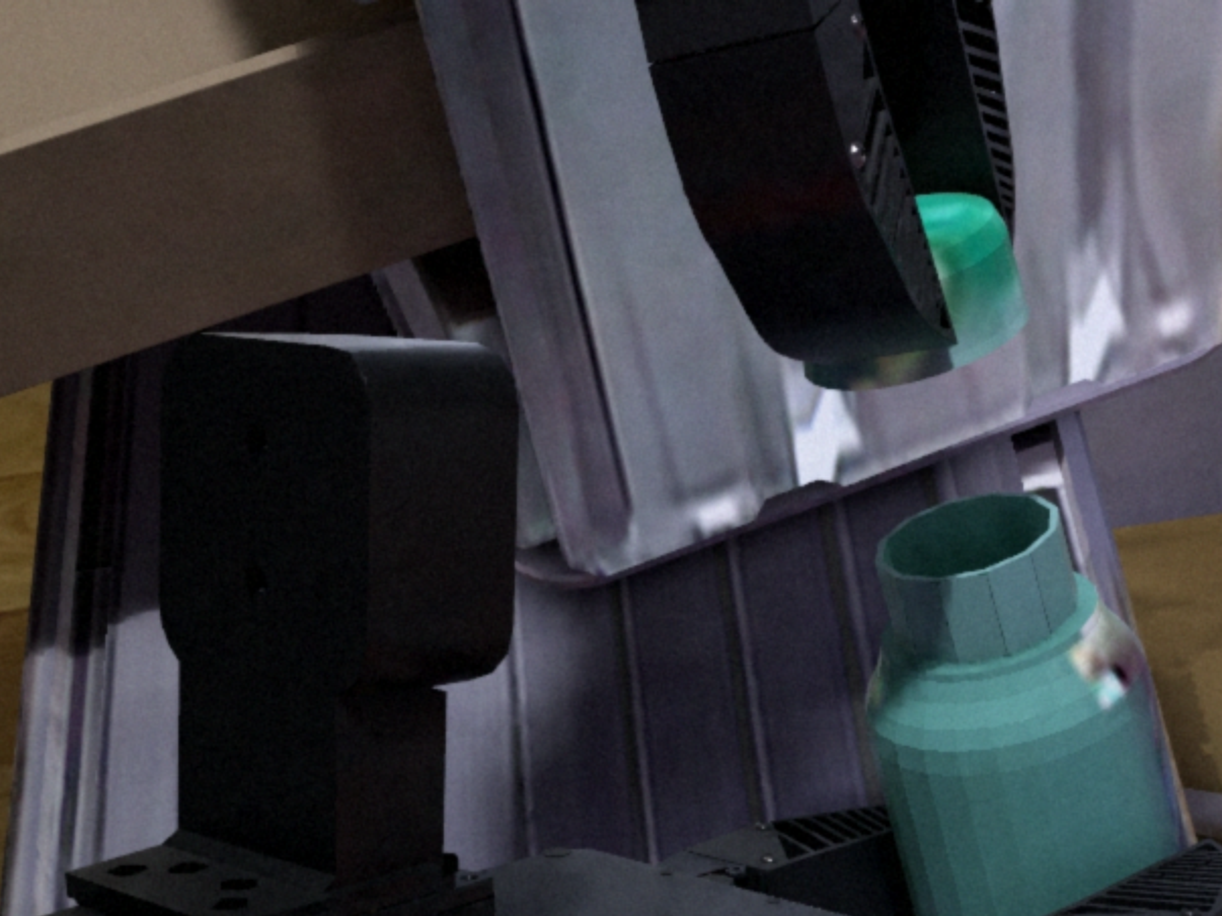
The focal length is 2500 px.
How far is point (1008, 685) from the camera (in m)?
0.44
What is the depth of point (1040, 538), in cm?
44.2
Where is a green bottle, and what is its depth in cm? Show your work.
Pixel: (1044, 787)
Edge pixels: (871, 746), (1150, 672)
Span in pixels = √((1150 − 871)² + (746 − 672)²) = 289 px
Real span ≈ 5.2 cm
Distance = focal length × real span / span in pixels = 2500 × 5.2 / 289 = 45.0 cm
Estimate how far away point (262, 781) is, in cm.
34.7
